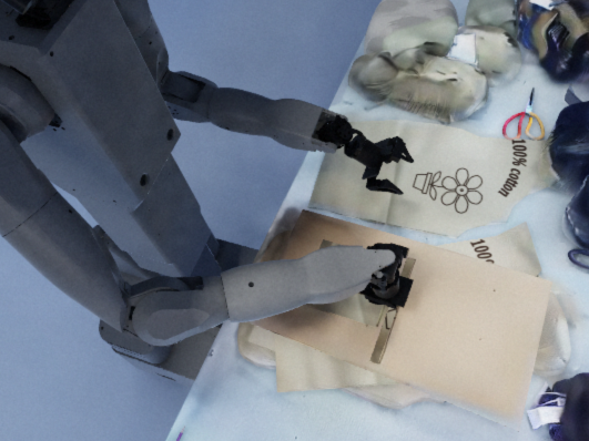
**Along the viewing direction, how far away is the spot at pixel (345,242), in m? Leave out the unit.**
1.48

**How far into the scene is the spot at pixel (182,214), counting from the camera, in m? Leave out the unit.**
1.56

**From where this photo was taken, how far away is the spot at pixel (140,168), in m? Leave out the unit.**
1.22

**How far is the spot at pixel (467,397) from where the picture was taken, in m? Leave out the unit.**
1.26

